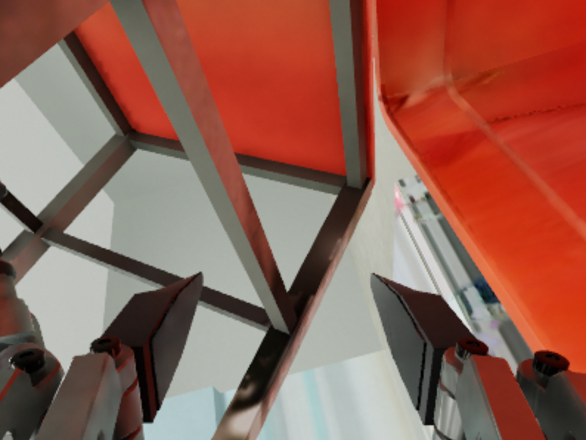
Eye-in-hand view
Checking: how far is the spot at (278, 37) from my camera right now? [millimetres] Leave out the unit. 379
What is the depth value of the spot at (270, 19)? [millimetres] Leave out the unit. 369
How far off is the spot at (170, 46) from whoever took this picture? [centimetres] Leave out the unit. 16.3
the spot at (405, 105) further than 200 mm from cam Yes.
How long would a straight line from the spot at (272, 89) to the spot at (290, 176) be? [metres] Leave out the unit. 0.108
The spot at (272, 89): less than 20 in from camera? Yes.
